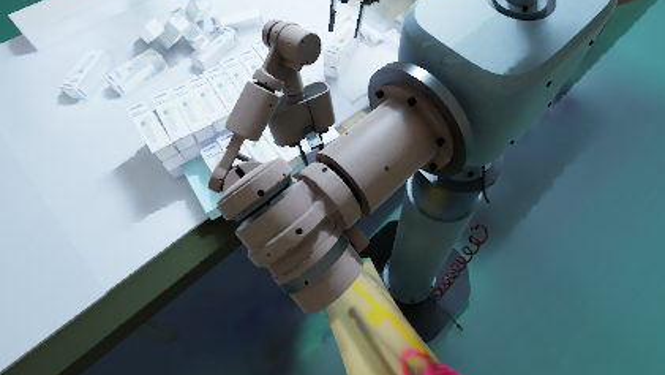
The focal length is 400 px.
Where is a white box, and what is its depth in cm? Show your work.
Position in the image: (81, 86)
Endpoints: (70, 96), (104, 51)
Apparent size = √((104 - 70)² + (96 - 51)²) = 56 px
Real size ≈ 16.0 cm
Depth = focal length · real size / apparent size = 400 · 16.0 / 56 = 114.3 cm
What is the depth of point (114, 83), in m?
1.10
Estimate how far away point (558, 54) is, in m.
0.45
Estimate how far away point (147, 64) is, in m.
1.15
